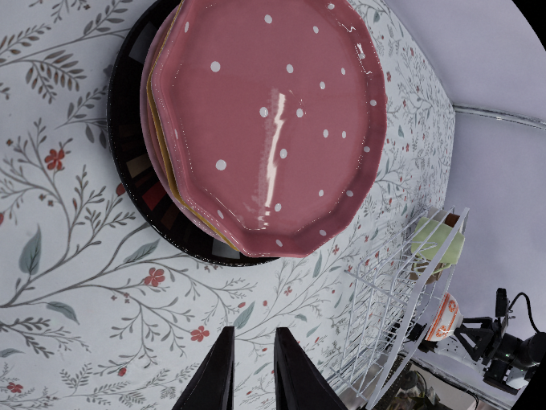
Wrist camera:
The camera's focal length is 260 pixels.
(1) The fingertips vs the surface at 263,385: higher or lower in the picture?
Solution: Higher.
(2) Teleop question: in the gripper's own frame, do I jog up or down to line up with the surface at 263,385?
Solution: Down.
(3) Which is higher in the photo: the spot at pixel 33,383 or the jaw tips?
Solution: The jaw tips.
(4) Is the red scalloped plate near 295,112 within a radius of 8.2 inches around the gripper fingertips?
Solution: Yes.
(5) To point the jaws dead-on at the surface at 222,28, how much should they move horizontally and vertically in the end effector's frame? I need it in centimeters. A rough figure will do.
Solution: 2 centimeters to the left / 13 centimeters up.
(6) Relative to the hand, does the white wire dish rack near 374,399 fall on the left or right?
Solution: Right.
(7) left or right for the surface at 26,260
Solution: Left.
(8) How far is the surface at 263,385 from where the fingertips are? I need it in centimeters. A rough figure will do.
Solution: 27 centimeters.
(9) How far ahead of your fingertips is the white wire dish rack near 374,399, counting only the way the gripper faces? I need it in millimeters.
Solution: 81 millimeters.
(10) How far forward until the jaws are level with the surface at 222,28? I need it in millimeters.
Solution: 75 millimeters.
